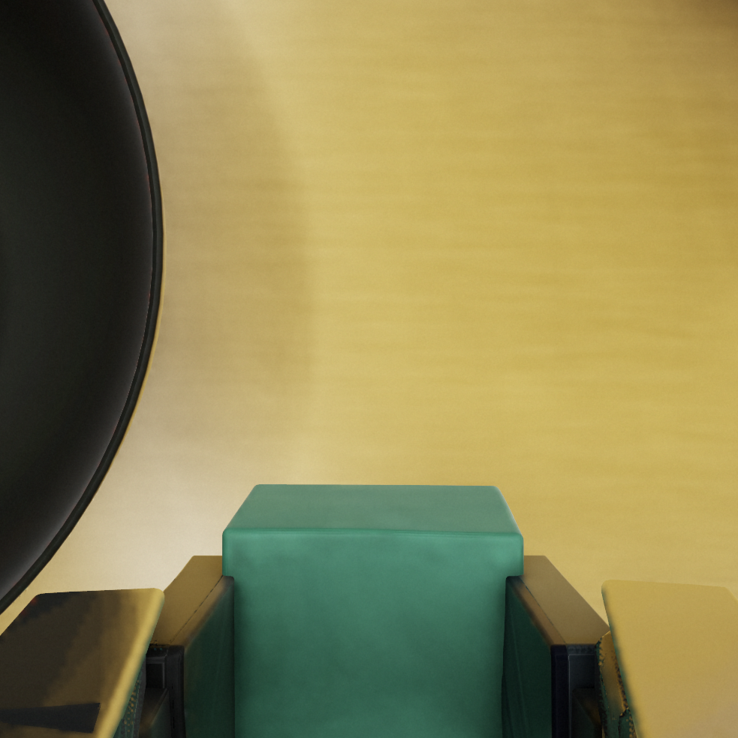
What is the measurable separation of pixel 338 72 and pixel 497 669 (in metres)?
0.154

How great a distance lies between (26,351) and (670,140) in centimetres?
15.9

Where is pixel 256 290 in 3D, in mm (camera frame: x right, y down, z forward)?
(-27, -19, 214)

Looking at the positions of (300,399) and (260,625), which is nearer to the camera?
(260,625)

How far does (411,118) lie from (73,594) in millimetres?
168

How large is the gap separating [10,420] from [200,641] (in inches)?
5.34

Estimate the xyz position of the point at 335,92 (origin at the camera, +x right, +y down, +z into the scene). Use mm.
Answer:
(-8, -65, 213)

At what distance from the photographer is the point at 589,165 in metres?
0.216

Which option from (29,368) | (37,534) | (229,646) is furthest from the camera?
(29,368)

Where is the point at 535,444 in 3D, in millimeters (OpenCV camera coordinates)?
(40, 18, 217)

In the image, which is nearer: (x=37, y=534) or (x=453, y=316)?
(x=37, y=534)

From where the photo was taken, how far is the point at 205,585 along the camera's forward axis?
9.7 centimetres

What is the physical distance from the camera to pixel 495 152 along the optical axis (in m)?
0.215

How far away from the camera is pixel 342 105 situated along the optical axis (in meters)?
0.214

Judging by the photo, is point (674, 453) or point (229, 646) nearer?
point (229, 646)

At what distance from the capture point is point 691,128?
21.6cm

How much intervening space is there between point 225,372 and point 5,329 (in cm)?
5.0

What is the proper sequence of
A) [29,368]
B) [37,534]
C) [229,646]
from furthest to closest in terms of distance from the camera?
1. [29,368]
2. [37,534]
3. [229,646]

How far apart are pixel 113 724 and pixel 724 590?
0.047 meters

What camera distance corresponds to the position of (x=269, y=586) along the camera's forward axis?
0.333ft

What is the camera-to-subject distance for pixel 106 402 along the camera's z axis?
0.182m

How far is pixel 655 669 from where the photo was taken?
0.169 feet

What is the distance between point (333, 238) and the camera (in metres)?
0.215
